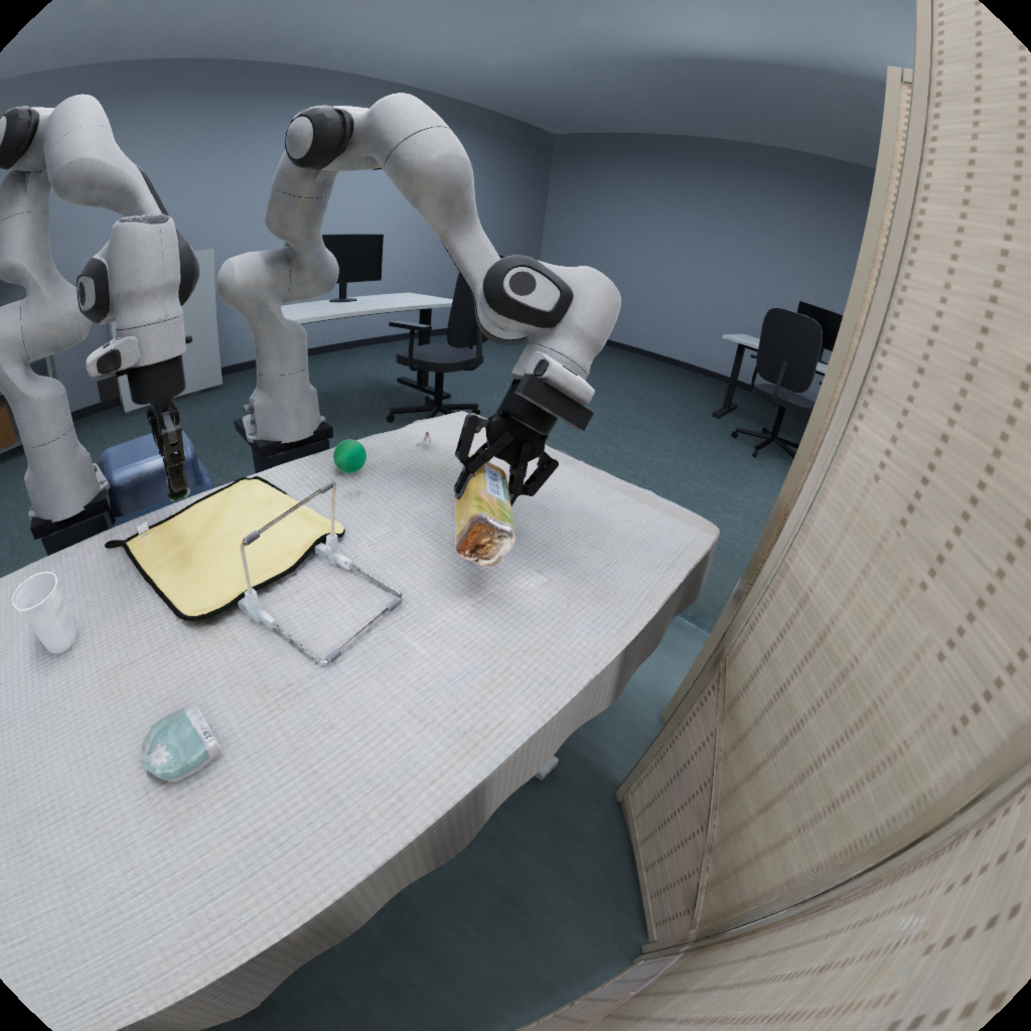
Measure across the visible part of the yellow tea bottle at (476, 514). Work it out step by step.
True size ≈ 7.1 cm
Opposite edges: (455, 514), (512, 514)
Size in the image = 512 - 455 = 57 px
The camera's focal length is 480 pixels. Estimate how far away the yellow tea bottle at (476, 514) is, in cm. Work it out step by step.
Depth = focal length × true size / size in the image = 480 × 7.1 / 57 = 59.8 cm
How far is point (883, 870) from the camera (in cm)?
27.7
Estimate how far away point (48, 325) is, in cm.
45.1
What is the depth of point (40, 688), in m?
0.340
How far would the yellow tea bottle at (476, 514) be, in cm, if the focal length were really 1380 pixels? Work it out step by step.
Depth = focal length × true size / size in the image = 1380 × 7.1 / 57 = 171.9 cm
